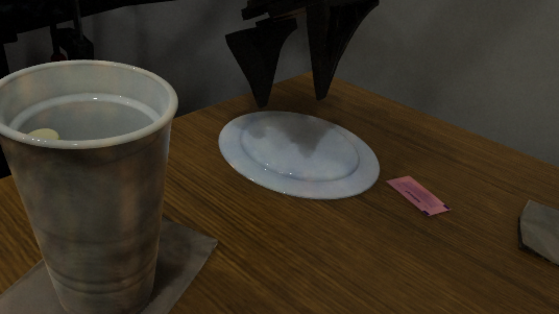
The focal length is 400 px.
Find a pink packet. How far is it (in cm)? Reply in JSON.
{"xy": [407, 185], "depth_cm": 43.2}
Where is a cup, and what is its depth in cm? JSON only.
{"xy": [97, 185], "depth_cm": 18.0}
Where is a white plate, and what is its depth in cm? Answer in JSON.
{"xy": [296, 143], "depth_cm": 46.0}
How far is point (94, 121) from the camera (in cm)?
24.1
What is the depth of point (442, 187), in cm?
44.3
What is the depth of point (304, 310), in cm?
29.1
